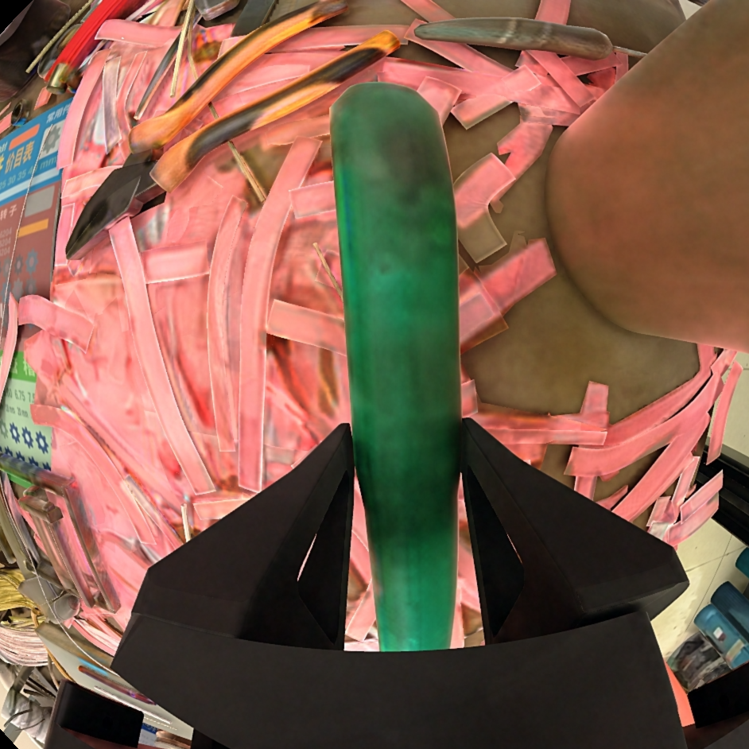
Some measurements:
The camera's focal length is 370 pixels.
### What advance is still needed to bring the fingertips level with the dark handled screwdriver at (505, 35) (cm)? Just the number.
9.7

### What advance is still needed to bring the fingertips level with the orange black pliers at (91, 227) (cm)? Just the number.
6.5

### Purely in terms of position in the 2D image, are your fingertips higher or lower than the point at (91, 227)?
lower

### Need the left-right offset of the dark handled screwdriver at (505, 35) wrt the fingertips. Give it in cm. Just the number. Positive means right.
+4.9

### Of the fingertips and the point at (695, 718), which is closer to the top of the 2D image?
the fingertips

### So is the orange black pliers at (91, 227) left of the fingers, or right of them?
left

